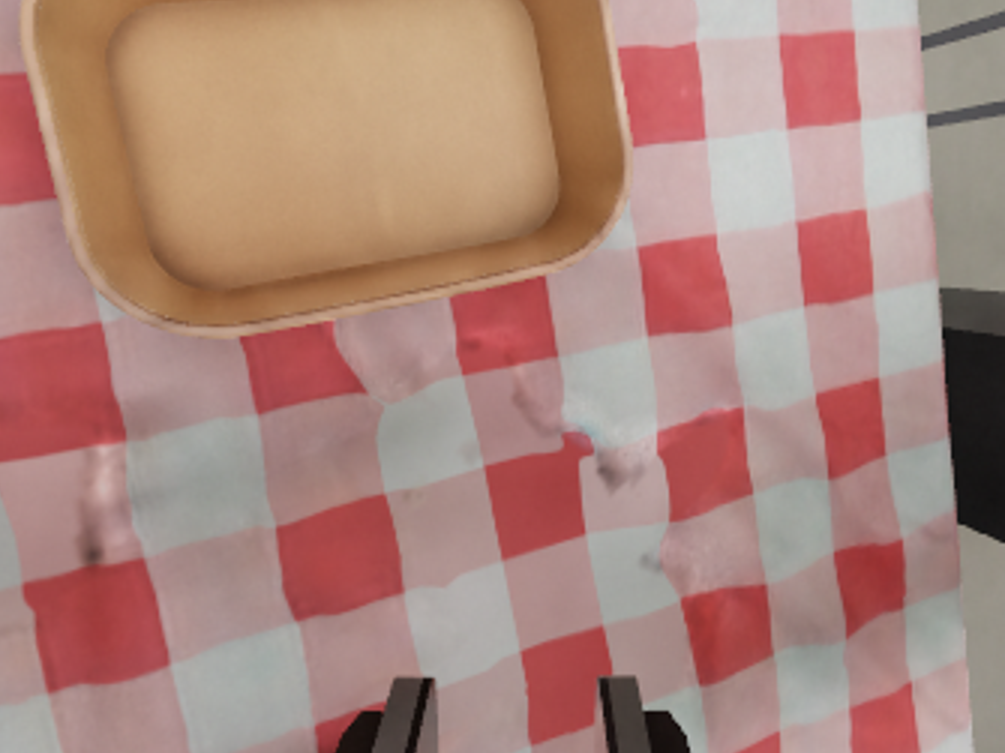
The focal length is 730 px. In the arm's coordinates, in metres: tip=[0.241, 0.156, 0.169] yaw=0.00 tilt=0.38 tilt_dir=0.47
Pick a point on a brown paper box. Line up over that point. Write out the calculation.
Brown paper box: pixel (448, 61)
Where the gripper would land: (389, 466)
Error right in the image ~ 0.022 m
Error up in the image ~ 0.150 m
Image right, in the arm's axes = (cos(yaw), sin(yaw)) = (cos(0.00), sin(0.00)) = (1.000, 0.000)
Image up, in the arm's axes = (-sin(yaw), cos(yaw)) = (0.000, 1.000)
Move = error right * image right + error up * image up = 0.022 * (1.000, 0.000) + 0.150 * (0.000, 1.000) = (0.022, 0.150) m
New position = tip + move = (0.241, 0.156) + (0.022, 0.150) = (0.263, 0.306) m
Length of the move = sqrt(0.022**2 + 0.150**2) = 0.152 m
Lined up to begin with (within 0.02 m)? 0.152 >= 0.02, so no
